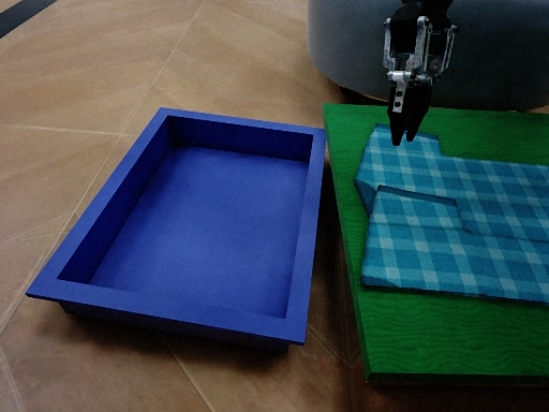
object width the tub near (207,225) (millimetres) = 296
